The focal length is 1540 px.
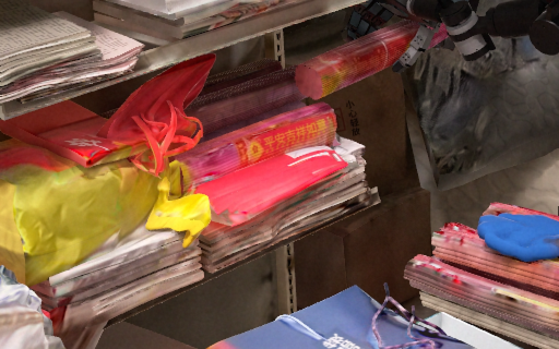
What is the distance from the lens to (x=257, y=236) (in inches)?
118.03

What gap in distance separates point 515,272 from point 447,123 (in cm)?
162.8

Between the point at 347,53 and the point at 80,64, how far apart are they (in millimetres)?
760

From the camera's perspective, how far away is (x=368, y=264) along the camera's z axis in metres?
4.09

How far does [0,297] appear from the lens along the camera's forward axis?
2.46 metres

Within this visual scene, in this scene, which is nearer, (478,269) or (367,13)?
(478,269)

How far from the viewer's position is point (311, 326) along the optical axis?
2169 mm

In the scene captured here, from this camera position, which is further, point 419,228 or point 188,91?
point 419,228

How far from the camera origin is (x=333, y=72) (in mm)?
3147

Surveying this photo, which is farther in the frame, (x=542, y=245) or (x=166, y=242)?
(x=166, y=242)

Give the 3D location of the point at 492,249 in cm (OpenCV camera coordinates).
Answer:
(34.3, 12.0, 247.4)

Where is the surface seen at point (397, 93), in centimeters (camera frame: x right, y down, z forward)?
(31.4, -21.6, 408.3)

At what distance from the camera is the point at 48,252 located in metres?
2.63

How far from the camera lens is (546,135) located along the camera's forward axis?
3.97 meters

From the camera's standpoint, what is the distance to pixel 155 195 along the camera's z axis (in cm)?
287.2

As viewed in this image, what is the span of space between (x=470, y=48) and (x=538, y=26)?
27.4 centimetres

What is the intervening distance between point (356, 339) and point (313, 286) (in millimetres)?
2047
